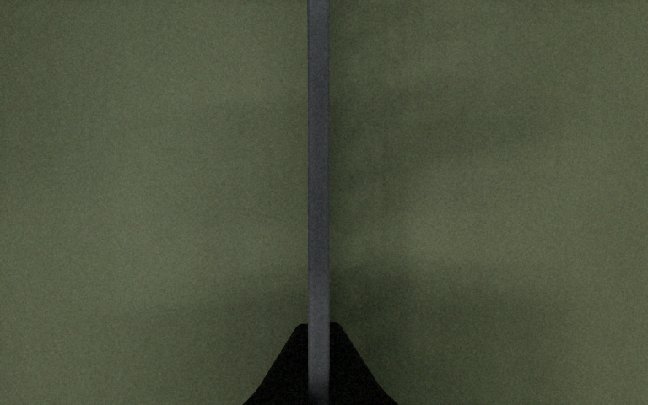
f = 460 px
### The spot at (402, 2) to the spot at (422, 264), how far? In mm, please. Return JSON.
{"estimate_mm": 101}

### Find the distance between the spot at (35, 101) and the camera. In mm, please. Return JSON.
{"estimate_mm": 173}

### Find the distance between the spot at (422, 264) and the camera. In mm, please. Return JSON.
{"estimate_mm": 175}

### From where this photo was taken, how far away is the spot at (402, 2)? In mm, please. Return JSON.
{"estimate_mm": 174}

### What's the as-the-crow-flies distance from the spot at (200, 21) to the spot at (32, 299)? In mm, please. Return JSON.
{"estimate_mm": 124}

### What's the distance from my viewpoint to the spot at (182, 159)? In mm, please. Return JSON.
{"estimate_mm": 174}

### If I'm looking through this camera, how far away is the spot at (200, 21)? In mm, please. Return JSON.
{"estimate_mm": 173}

